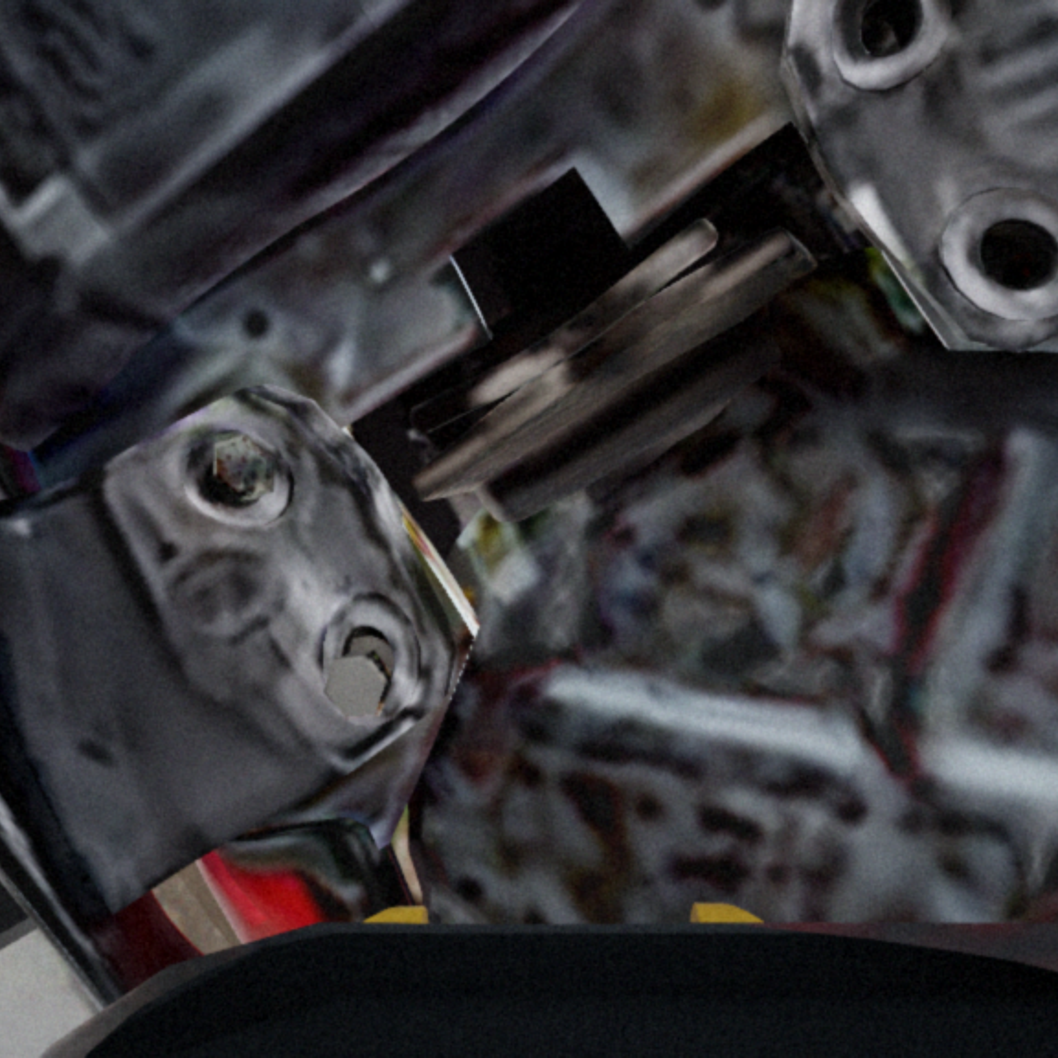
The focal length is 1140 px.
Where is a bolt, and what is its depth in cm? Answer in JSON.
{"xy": [371, 680], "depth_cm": 17.8}
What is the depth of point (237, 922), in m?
0.22
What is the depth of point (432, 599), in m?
0.18
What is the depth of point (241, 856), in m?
0.21
